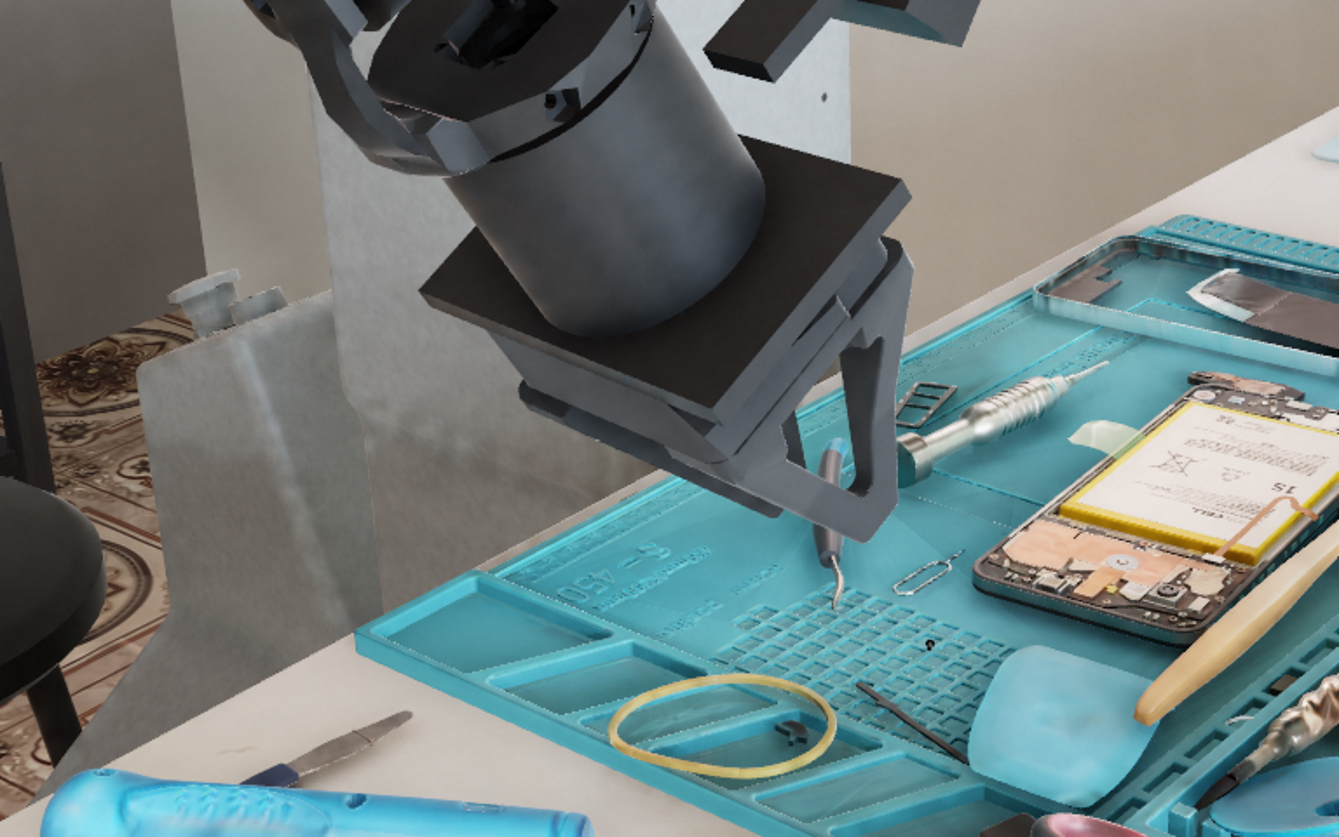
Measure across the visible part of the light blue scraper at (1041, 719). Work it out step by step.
Physical size ≈ 4.7 cm
Opposite edges: (983, 700), (1141, 753)
Size in pixels = √((1141 − 983)² + (753 − 700)²) = 167 px
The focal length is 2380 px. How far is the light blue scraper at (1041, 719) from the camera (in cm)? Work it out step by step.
Depth = focal length × physical size / size in pixels = 2380 × 4.7 / 167 = 67.0 cm
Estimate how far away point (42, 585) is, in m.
1.360
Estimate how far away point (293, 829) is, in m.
0.548
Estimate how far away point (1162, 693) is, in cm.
62.5
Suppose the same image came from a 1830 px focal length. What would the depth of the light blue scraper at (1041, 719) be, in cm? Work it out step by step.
Depth = focal length × physical size / size in pixels = 1830 × 4.7 / 167 = 51.5 cm
